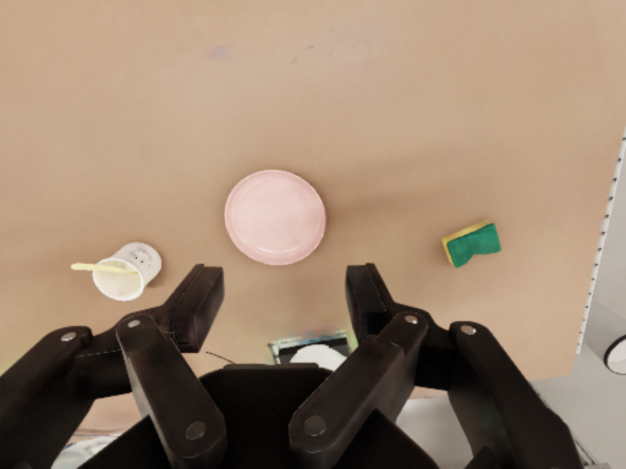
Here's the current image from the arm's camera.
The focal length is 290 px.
Estimate how far from the lens the white cup seen at column 108, row 285 is.
59.1 centimetres

Answer this for the image: the spot at column 303, row 12 closer to the camera than the pink plate seen at column 261, row 202?
yep

How much is the distance from the spot at column 492, row 34 to the white cup seen at column 108, row 285?
83.4 centimetres

